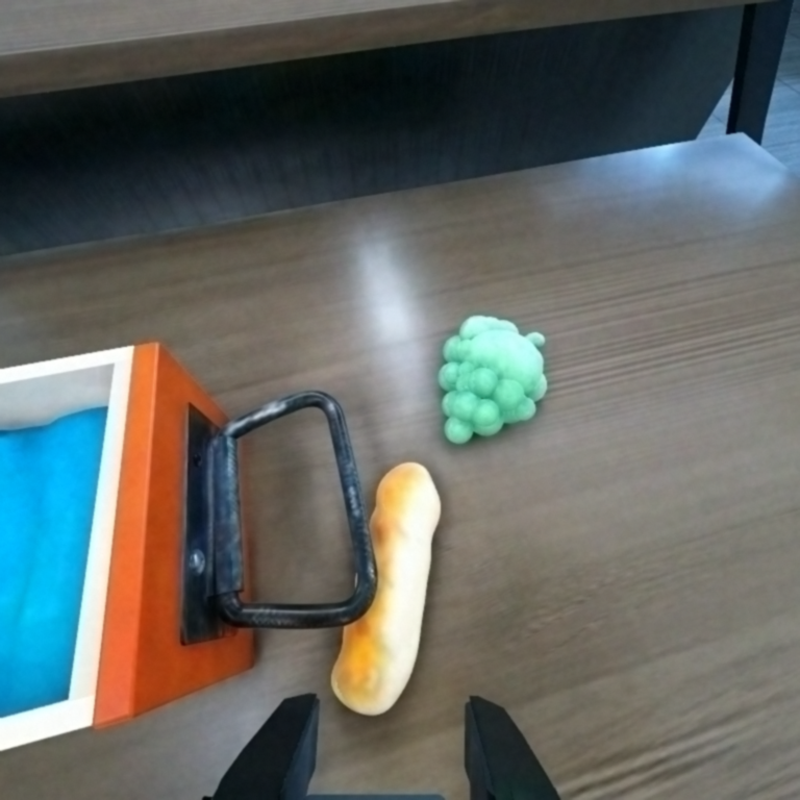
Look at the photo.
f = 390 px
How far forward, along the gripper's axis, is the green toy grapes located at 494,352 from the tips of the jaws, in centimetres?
approximately 6.5 centimetres

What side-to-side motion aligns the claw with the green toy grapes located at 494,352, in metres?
0.051 metres right

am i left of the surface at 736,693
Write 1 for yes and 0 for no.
1

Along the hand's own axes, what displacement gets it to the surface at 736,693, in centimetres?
14.4 centimetres right, 1.2 centimetres down, 3.1 centimetres forward

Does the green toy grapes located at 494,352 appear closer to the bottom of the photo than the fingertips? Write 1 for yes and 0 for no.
0

